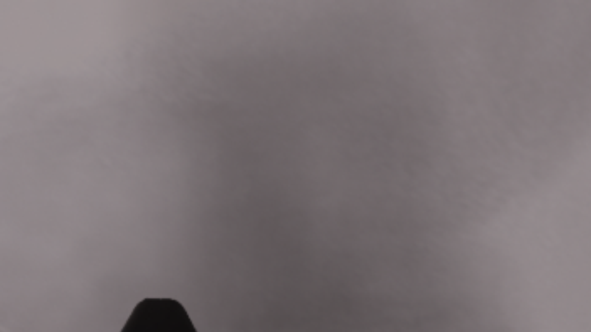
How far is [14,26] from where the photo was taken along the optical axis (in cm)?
18.4

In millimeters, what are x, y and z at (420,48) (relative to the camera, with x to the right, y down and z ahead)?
(24, -23, 206)

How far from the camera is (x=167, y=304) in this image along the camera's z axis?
0.111m

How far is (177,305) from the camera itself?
111mm

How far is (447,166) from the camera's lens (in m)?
0.211

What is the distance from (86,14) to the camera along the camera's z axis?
18.8 centimetres

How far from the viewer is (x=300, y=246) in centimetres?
20.6

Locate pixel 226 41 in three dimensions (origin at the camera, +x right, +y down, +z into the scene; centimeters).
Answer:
(-1.3, -2.3, 19.7)

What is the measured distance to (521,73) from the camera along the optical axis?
0.683ft

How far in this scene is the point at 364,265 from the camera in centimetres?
21.0

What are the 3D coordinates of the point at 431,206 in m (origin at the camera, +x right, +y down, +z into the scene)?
(0.026, 0.008, 0.211)

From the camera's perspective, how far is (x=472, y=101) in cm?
20.9
